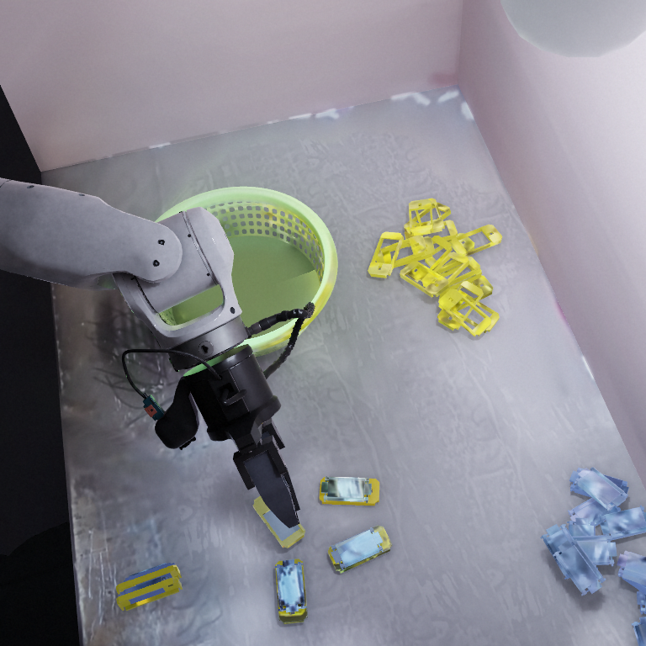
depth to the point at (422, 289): 1111 mm.
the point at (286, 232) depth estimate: 1184 mm.
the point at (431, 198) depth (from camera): 1204 mm.
